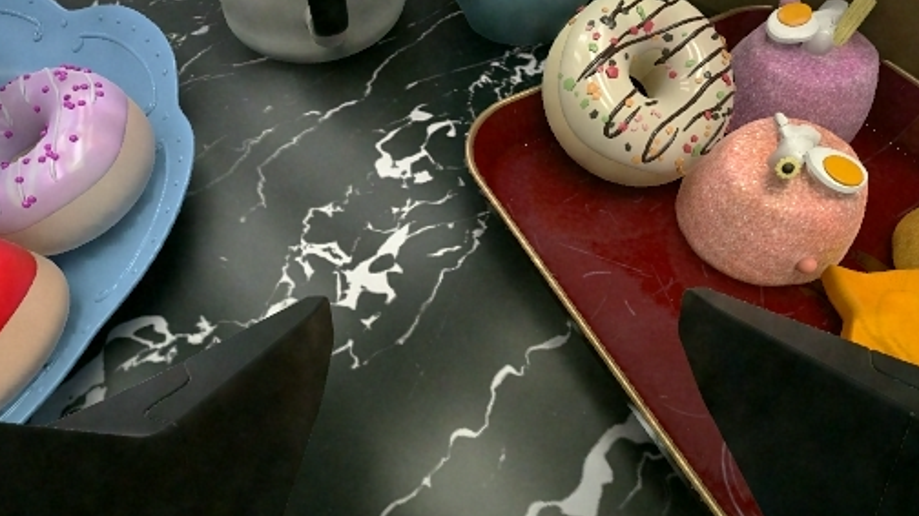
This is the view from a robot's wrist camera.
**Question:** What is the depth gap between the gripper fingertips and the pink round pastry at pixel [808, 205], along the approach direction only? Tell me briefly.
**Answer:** About 5.8 centimeters.

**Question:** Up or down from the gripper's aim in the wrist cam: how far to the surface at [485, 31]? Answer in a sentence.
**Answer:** You need 4.9 centimeters up.

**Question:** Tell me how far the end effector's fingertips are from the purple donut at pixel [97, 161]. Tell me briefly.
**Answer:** About 14.5 centimeters.

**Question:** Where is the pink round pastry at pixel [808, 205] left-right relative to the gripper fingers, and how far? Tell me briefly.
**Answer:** Maybe 9.2 centimeters to the right.

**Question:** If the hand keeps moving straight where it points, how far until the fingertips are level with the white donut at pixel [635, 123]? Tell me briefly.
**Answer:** Approximately 8.4 centimeters.

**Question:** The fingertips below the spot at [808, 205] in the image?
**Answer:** Yes.

